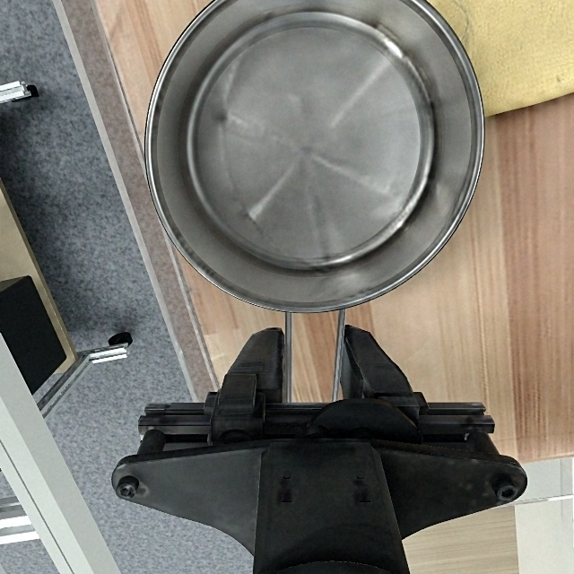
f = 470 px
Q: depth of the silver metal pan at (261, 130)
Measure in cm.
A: 16.1 cm
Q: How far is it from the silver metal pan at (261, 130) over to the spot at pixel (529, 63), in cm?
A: 9.9 cm
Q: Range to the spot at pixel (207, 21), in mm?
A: 127 mm
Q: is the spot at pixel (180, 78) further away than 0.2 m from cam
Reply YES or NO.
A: NO
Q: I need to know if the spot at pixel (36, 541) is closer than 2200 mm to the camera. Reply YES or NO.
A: YES
